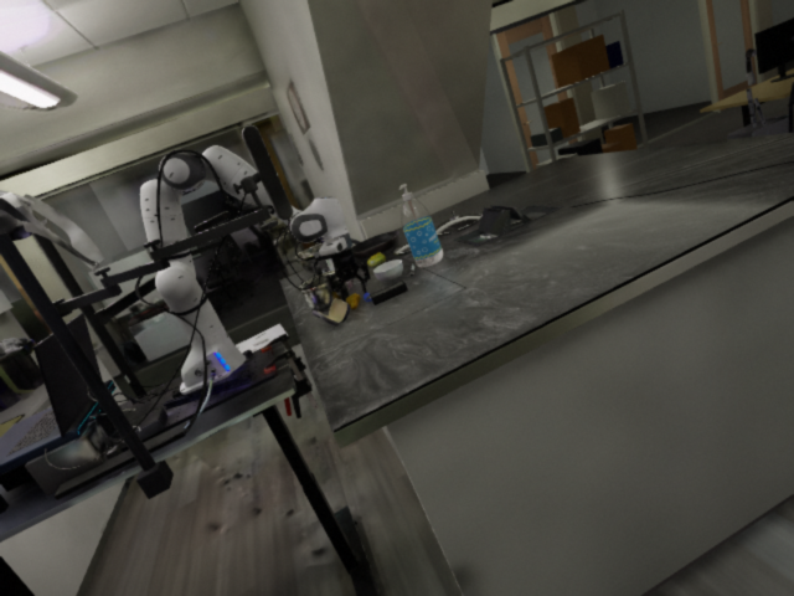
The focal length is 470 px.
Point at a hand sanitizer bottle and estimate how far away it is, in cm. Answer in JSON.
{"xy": [423, 245], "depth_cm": 167.7}
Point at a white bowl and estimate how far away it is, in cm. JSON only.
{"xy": [393, 272], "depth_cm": 169.0}
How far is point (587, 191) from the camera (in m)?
1.882
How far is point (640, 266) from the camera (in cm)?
109.3
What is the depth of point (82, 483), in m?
1.245
